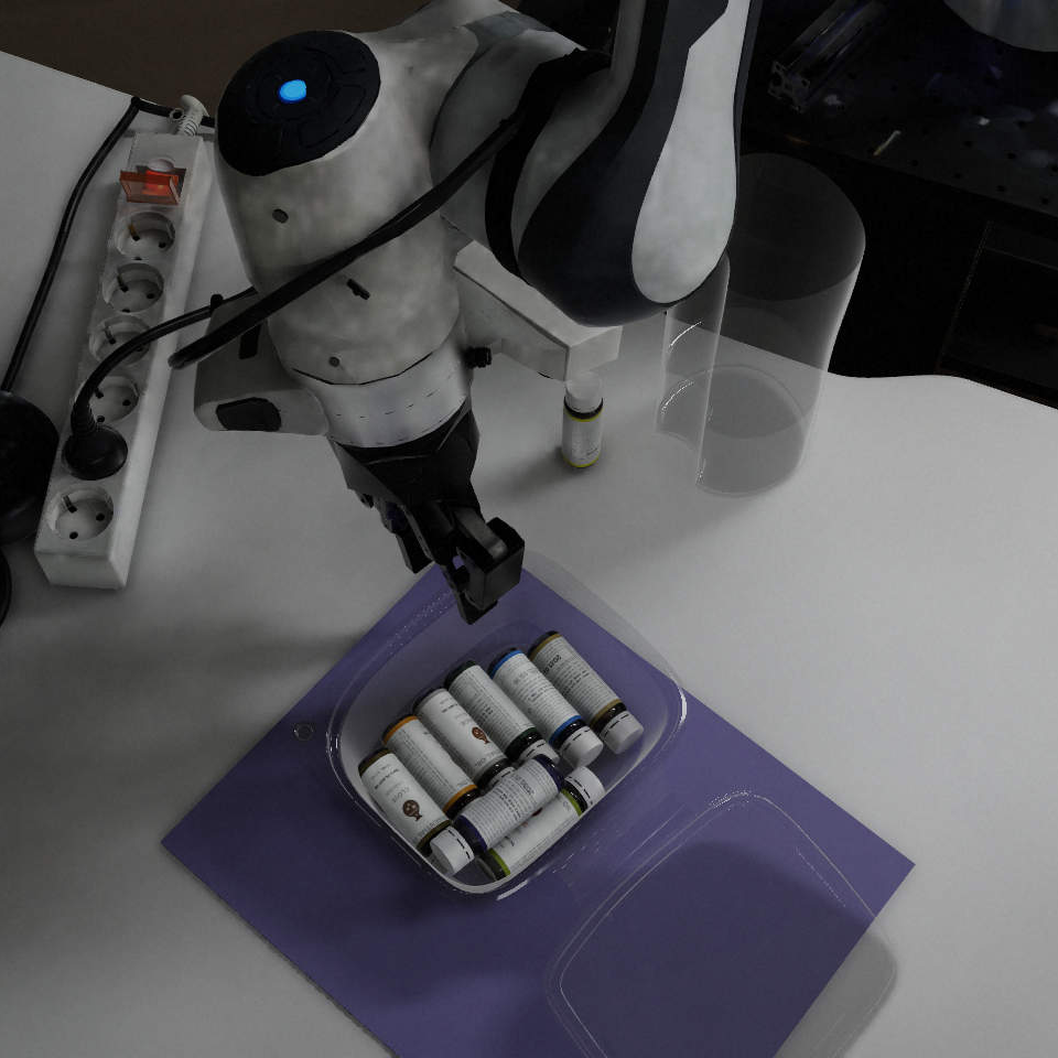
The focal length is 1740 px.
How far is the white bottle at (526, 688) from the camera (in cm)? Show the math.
Actual span ≈ 6.4 cm
Opposite edges: (496, 655), (570, 736)
Apparent span = sqrt((570 - 496)^2 + (736 - 655)^2) = 110 px
Depth = focal length * actual span / apparent span = 1740 * 6.4 / 110 = 101.2 cm
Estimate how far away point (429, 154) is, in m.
0.743
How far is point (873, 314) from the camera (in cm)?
135.9
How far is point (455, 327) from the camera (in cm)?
78.8
